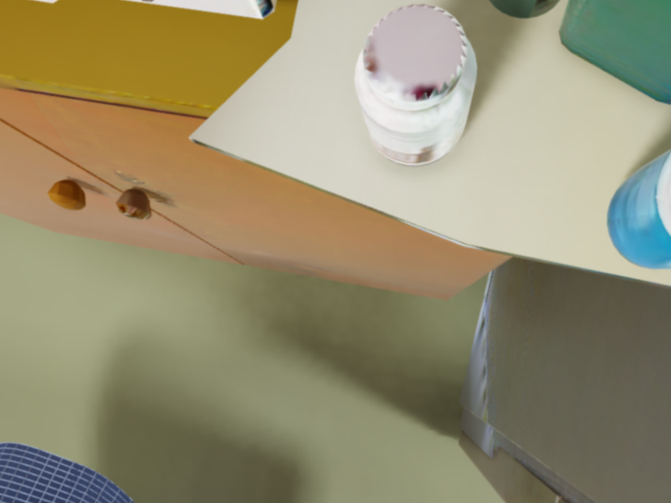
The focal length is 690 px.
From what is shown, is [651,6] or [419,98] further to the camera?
[651,6]

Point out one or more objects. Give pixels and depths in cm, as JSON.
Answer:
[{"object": "white plastic bottle", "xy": [434, 81], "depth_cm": 24.6}]

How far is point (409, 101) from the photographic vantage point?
0.25m

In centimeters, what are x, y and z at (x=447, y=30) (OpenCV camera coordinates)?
(4.1, -8.0, 24.8)

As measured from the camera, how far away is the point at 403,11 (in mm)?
250

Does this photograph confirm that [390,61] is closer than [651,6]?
Yes

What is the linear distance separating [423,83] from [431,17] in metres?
0.03

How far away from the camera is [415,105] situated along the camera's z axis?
0.25 m

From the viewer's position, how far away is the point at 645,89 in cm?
33.8

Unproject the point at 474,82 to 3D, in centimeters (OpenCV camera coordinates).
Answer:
(5.5, -6.7, 27.0)

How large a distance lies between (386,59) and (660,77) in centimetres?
15.0

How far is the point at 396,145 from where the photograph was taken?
0.985 feet

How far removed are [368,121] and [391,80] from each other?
0.150 feet

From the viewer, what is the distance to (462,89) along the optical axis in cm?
26.5

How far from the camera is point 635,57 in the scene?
317 millimetres

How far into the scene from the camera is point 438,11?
249mm
